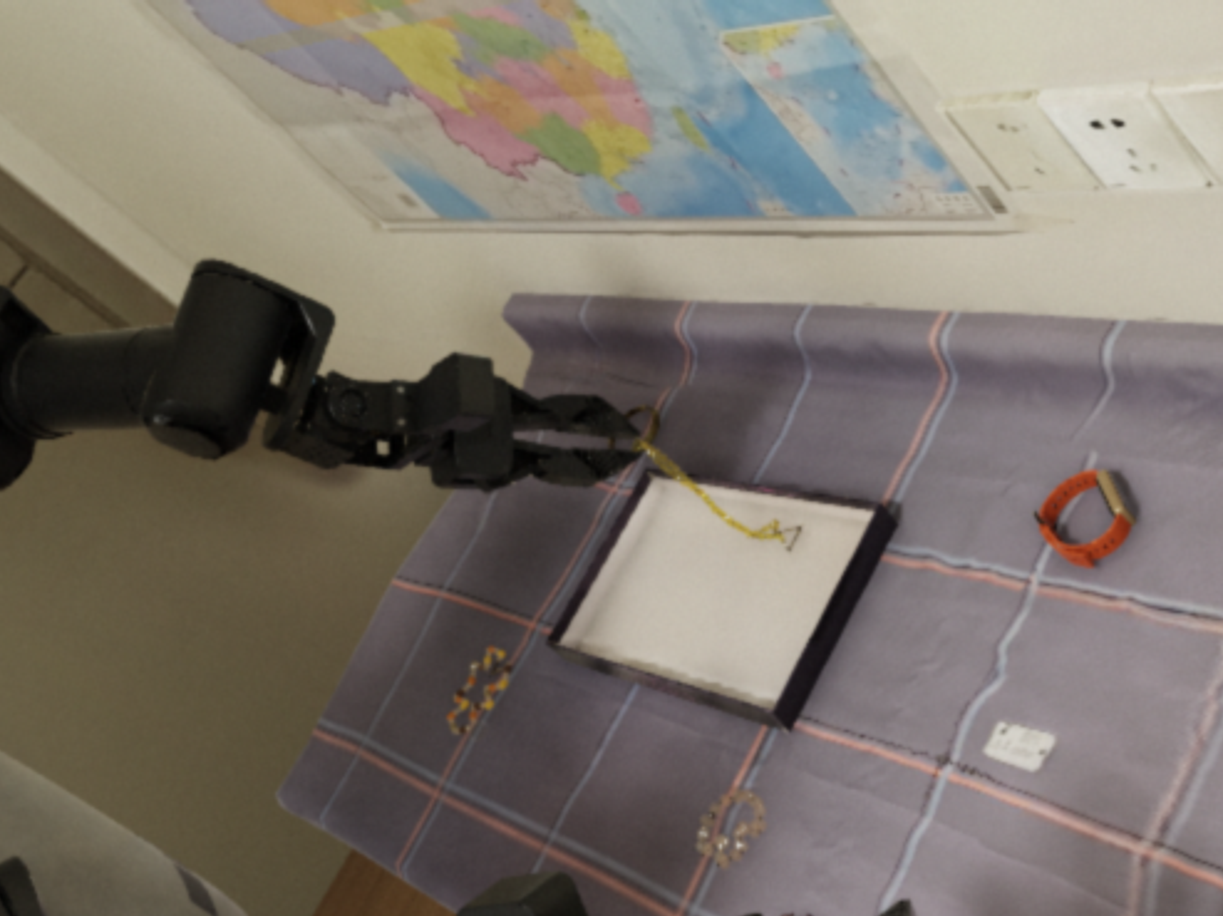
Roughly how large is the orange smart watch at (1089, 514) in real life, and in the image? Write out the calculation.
Real size: about 6.3 cm
Opposite edges: (1054, 550), (1118, 486)
Size in the image = sqrt((1118 - 1054)^2 + (550 - 486)^2) = 91 px
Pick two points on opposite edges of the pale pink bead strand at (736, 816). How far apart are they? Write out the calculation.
Real size: about 5.9 cm
Opposite edges: (707, 856), (754, 794)
Size in the image = sqrt((754 - 707)^2 + (856 - 794)^2) = 78 px
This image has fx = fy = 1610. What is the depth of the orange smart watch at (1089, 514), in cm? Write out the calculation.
Depth = focal length * real size / size in the image = 1610 * 6.3 / 91 = 111.5 cm
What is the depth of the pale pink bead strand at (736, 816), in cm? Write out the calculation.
Depth = focal length * real size / size in the image = 1610 * 5.9 / 78 = 121.8 cm
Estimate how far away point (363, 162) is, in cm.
175.9
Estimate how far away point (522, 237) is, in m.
1.705
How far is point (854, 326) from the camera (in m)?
1.404
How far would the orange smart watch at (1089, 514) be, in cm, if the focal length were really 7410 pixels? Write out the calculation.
Depth = focal length * real size / size in the image = 7410 * 6.3 / 91 = 513.0 cm
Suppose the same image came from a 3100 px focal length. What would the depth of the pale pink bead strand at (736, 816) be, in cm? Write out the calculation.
Depth = focal length * real size / size in the image = 3100 * 5.9 / 78 = 234.5 cm
